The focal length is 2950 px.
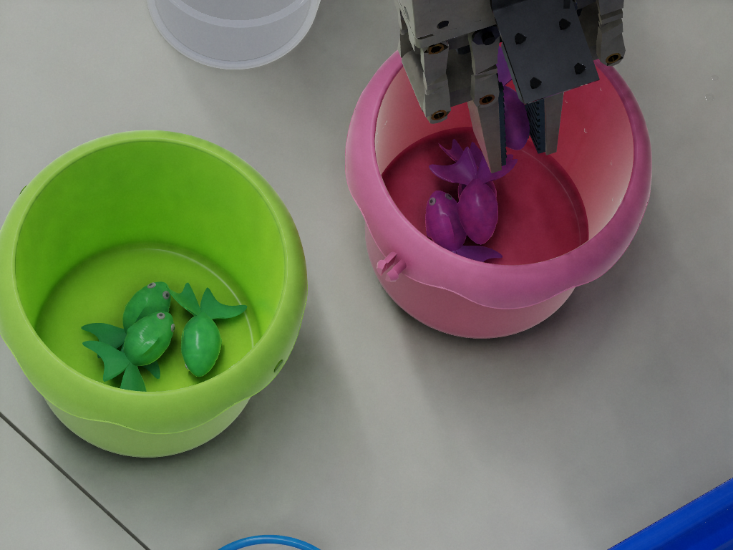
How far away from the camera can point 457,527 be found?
1176mm

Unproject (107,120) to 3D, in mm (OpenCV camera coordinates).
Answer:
(-108, -64, 1227)

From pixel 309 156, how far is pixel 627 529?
0.204 m

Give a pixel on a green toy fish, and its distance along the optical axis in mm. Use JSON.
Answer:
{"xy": [198, 329], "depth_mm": 1178}

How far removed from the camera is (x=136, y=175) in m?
1.147

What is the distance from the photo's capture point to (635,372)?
120.6cm

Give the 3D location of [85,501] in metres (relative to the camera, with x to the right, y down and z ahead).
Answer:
(-0.111, 0.090, 1.167)

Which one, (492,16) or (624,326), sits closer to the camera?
(492,16)

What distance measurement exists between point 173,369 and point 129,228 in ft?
0.195

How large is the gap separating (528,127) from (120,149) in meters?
0.155

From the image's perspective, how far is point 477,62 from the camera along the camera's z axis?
1.037 metres

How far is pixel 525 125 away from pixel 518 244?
114 mm

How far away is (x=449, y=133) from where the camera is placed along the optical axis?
4.045ft

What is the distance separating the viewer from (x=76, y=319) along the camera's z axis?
1193mm

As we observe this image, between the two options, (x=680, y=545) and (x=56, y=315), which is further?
(x=56, y=315)

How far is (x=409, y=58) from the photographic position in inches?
41.96

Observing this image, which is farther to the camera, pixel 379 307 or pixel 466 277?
pixel 379 307

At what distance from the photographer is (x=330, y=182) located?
1225 mm
